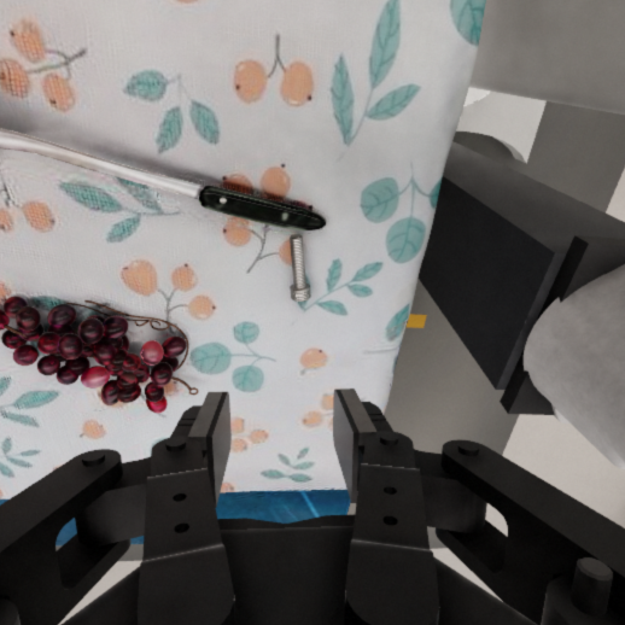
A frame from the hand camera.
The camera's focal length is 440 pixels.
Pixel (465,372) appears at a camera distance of 1.290 metres.
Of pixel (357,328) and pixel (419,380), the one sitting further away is pixel (419,380).
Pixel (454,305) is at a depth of 0.528 metres.
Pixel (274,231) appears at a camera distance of 0.326 metres.
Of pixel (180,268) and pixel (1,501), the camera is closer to pixel (180,268).
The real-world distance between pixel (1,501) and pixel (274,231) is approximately 0.414 metres.
